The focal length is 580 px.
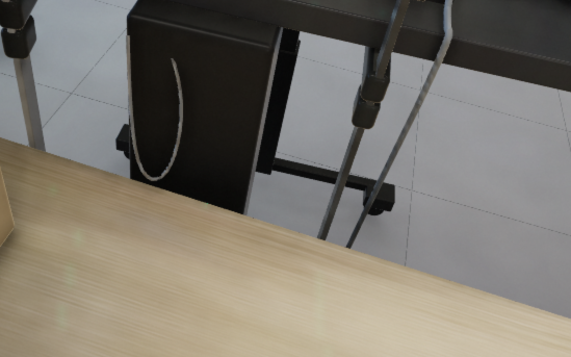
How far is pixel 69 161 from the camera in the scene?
14.96 inches

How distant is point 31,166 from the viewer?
0.37 m

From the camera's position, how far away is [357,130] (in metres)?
0.35

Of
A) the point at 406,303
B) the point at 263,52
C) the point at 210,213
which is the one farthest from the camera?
the point at 210,213

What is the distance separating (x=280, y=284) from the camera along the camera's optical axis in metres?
0.34

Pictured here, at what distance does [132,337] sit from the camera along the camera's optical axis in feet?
0.99

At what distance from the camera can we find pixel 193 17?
330 millimetres

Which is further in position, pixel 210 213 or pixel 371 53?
pixel 210 213

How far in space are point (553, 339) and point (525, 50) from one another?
170 mm

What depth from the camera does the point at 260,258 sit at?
352 millimetres

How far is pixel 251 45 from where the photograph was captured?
323 mm

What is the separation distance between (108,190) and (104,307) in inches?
3.39

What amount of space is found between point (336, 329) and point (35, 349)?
0.16 metres

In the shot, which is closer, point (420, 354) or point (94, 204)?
point (420, 354)

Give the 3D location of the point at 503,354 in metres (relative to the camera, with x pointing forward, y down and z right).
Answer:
(0.334, 0.101, 0.125)

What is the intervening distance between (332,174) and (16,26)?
150.2cm

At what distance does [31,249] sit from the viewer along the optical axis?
0.33m

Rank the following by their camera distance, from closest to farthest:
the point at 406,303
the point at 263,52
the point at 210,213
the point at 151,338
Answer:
the point at 151,338 → the point at 263,52 → the point at 406,303 → the point at 210,213

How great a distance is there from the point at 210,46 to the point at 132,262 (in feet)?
0.43

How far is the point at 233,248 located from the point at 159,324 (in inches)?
2.65

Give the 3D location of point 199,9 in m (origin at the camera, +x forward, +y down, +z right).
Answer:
(0.337, -0.097, -0.050)

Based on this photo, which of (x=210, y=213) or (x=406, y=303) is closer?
(x=406, y=303)

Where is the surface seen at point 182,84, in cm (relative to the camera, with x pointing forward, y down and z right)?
(34.7, -5.6, -6.2)
